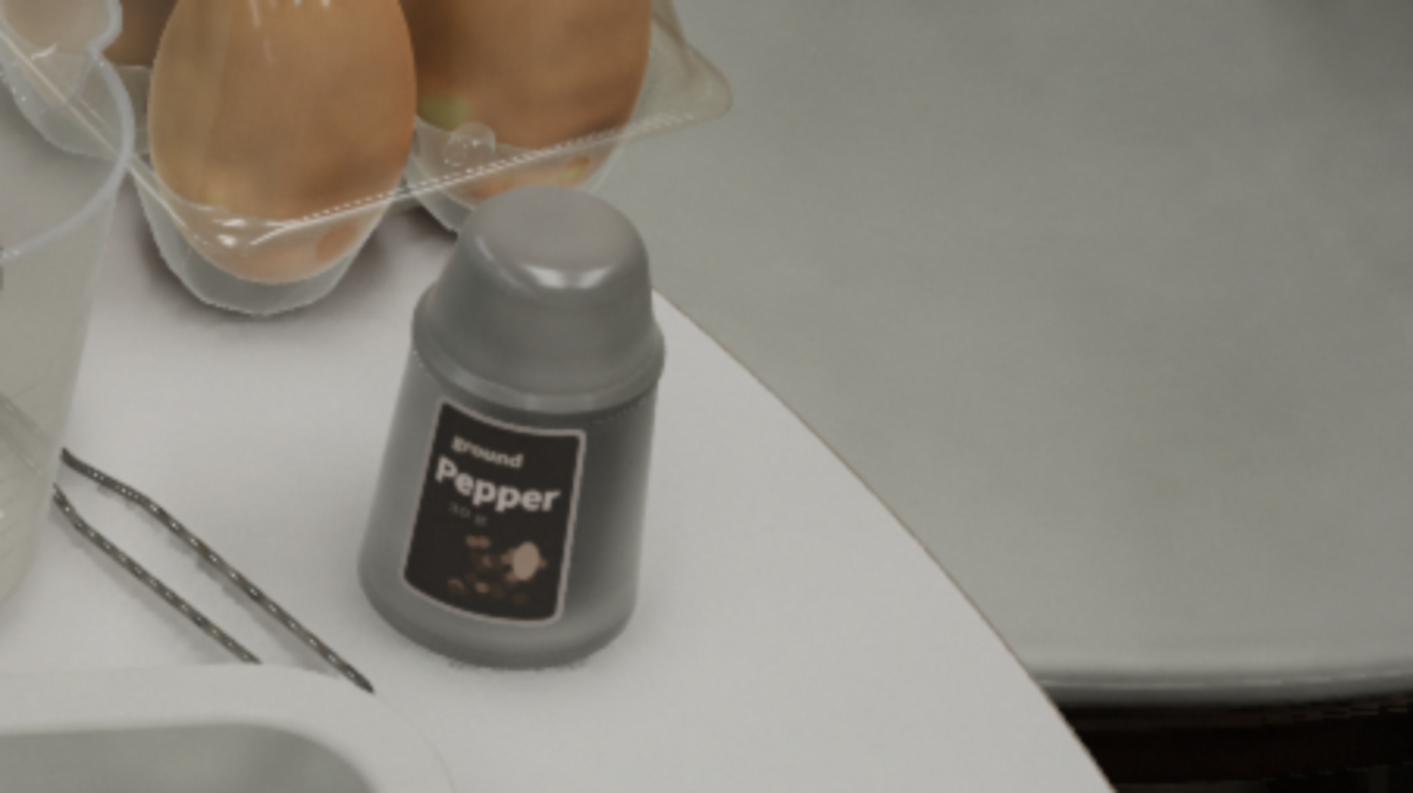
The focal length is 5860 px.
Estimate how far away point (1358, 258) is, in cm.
163.7
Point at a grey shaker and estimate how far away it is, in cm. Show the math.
Position in the image: (518, 562)
Opposite edges: (487, 667), (542, 185)
Apparent span = sqrt((542 - 487)^2 + (667 - 185)^2) = 485 px
Real span: about 7.7 cm
Distance = focal length * real span / apparent span = 5860 * 7.7 / 485 = 93.0 cm
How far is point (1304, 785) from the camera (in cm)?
204.2
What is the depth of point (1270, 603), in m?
1.489
